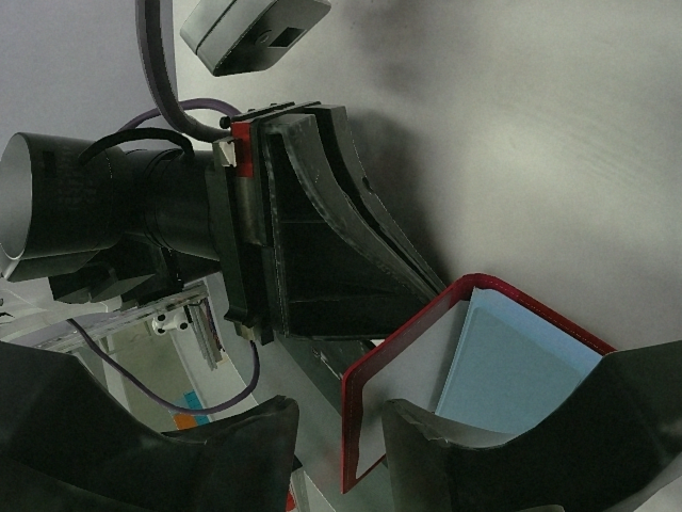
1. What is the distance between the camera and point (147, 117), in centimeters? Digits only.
19.7
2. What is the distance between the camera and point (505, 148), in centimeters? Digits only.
11.7
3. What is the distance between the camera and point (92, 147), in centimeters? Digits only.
11.8
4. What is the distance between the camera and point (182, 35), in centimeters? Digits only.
10.0
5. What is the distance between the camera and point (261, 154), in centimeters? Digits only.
12.0
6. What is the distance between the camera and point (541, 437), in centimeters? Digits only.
3.3
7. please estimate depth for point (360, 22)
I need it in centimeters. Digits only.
15.0
